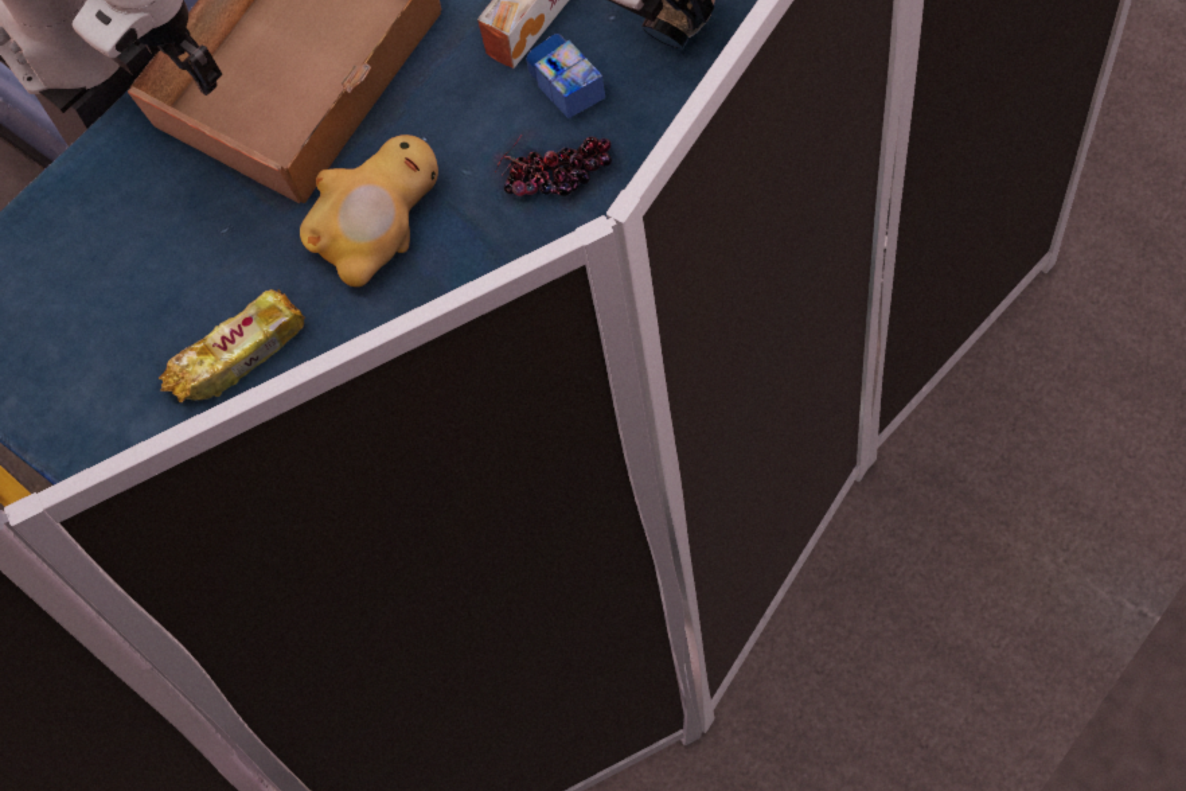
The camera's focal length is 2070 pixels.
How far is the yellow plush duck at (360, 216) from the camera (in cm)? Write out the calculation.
True size ≈ 19.5 cm
Endpoints: (337, 272), (394, 137)
Apparent size = √((394 − 337)² + (272 − 137)²) = 147 px
Depth = focal length × true size / apparent size = 2070 × 19.5 / 147 = 274.6 cm
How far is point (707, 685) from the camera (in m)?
3.056
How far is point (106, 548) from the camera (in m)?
1.697
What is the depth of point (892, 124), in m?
2.329
